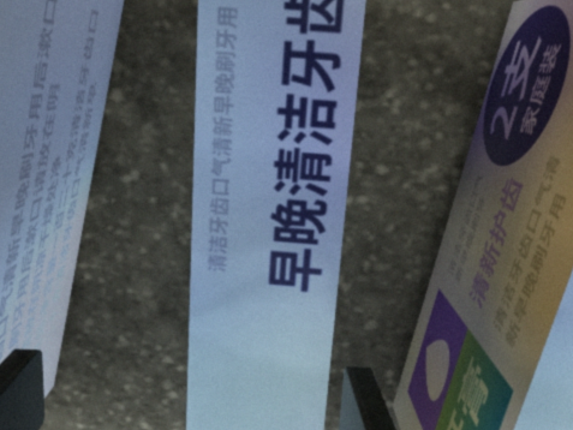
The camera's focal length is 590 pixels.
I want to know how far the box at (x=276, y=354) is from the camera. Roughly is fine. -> around 0.20 m
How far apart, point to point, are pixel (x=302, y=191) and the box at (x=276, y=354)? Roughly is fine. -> around 0.06 m
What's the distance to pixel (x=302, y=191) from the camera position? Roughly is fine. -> around 0.19 m
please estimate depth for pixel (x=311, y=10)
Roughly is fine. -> around 0.17 m
